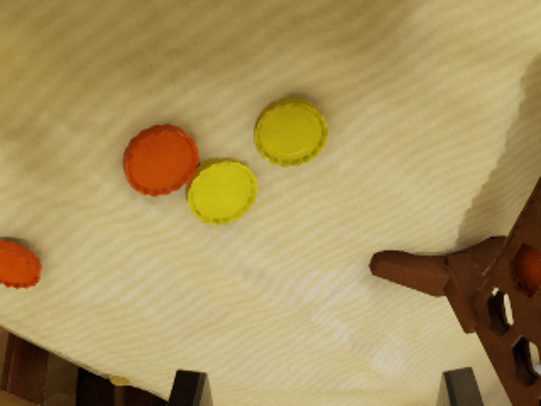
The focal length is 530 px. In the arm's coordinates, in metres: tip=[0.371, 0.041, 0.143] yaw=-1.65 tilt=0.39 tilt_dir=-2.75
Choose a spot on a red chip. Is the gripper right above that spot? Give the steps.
Red chip: at (169, 170)
Spot straight below the gripper: (261, 84)
Gap right in the image: about -0.042 m
Gap up in the image: about -0.028 m
Image right, in the arm's axes = (cos(yaw), sin(yaw)) = (cos(-1.65), sin(-1.65)) = (-0.079, -0.997)
Image up, in the arm's axes = (-sin(yaw), cos(yaw)) = (0.997, -0.079)
Move = gap right * image right + gap up * image up = -0.042 * (-0.079, -0.997) + (-0.028) * (0.997, -0.079) = (-0.025, 0.044) m
Target = tip + move = (0.371, 0.041) + (-0.025, 0.044) = (0.346, 0.085) m
Length of the move = sqrt((-0.025)^2 + 0.044^2) = 0.051 m
Lined up (within 0.02 m)? 0.051 >= 0.02, so no
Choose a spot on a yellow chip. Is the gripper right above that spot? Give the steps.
Yellow chip: at (303, 126)
Spot straight below the gripper: (261, 84)
Gap right in the image: about 0.017 m
Gap up in the image: about -0.022 m
Image right, in the arm's axes = (cos(yaw), sin(yaw)) = (cos(-1.65), sin(-1.65)) = (-0.079, -0.997)
Image up, in the arm's axes = (-sin(yaw), cos(yaw)) = (0.997, -0.079)
Move = gap right * image right + gap up * image up = 0.017 * (-0.079, -0.997) + (-0.022) * (0.997, -0.079) = (-0.023, -0.015) m
Target = tip + move = (0.371, 0.041) + (-0.023, -0.015) = (0.348, 0.026) m
Length of the move = sqrt((-0.023)^2 + (-0.015)^2) = 0.027 m
Lined up (within 0.02 m)? 0.027 >= 0.02, so no
